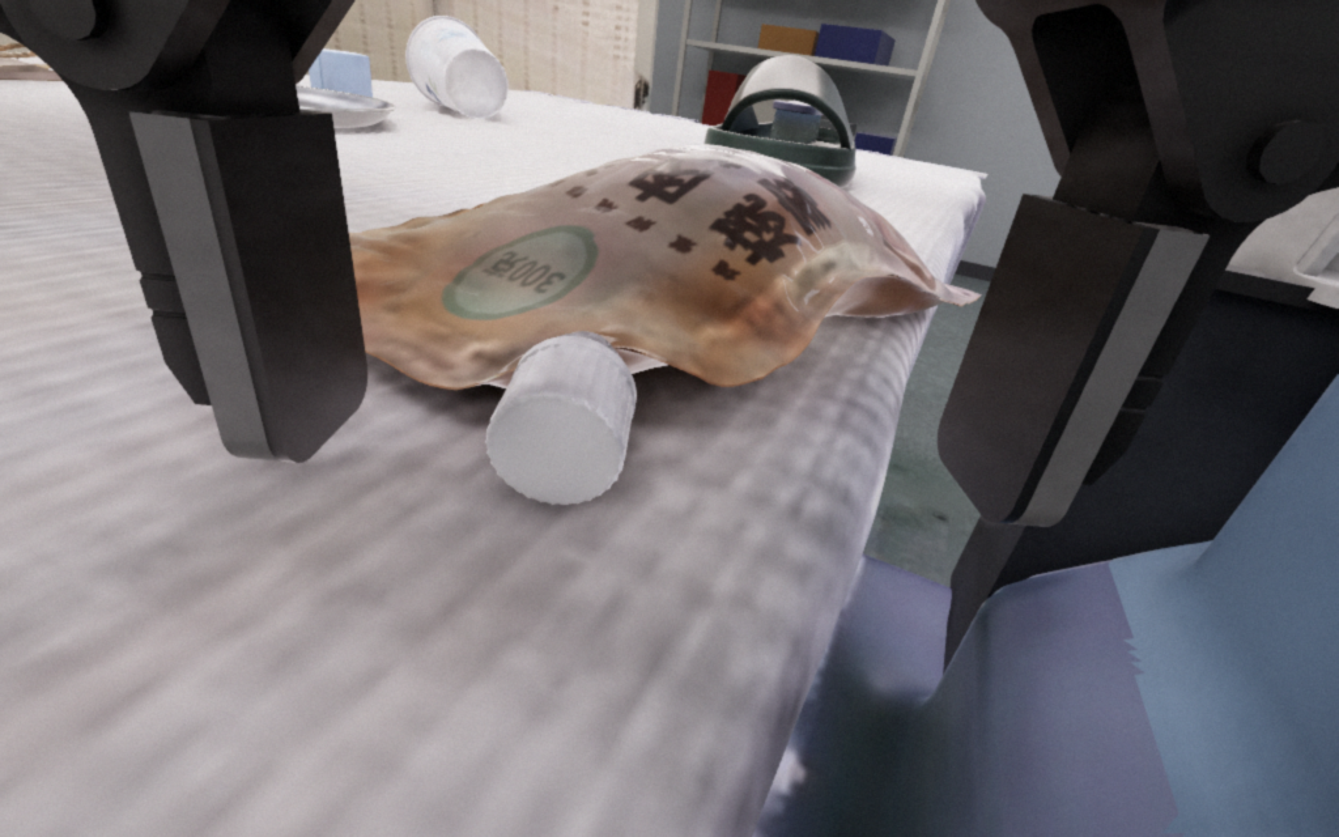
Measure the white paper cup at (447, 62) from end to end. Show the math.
Real size ≈ 10.5 cm
Edges: (414, 29), (497, 112)
Size in the image = √((497 - 414)² + (112 - 29)²) = 117 px
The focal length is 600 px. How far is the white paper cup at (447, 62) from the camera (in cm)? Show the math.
Distance = focal length · real size / size in the image = 600 · 10.5 / 117 = 53.8 cm
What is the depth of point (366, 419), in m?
0.099
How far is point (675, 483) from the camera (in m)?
0.095
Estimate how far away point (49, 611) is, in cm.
6.1
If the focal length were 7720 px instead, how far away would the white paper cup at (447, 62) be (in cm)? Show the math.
Distance = focal length · real size / size in the image = 7720 · 10.5 / 117 = 692.8 cm
